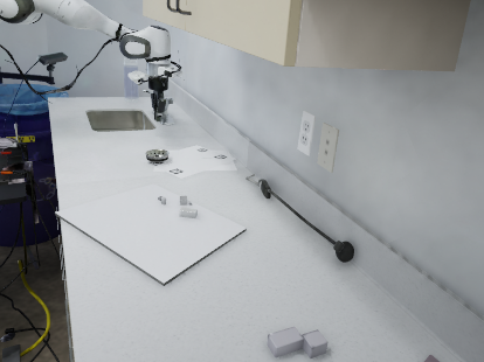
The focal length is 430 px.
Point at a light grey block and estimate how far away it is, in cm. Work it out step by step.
Position in the image: (291, 334)
Opposite edges: (266, 341), (327, 343)
Size in the image = sqrt((327 - 266)**2 + (343 - 341)**2) = 61 px
Real size ~ 10.6 cm
Depth = focal length * real size / size in the image = 430 * 10.6 / 61 = 74.7 cm
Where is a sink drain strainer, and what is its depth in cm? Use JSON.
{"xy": [159, 155], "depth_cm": 157.8}
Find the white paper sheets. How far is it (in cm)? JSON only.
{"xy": [205, 160], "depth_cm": 160.4}
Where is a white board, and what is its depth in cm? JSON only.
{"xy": [153, 238], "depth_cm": 105.3}
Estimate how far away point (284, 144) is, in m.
1.352
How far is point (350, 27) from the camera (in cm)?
63.8
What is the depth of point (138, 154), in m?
1.599
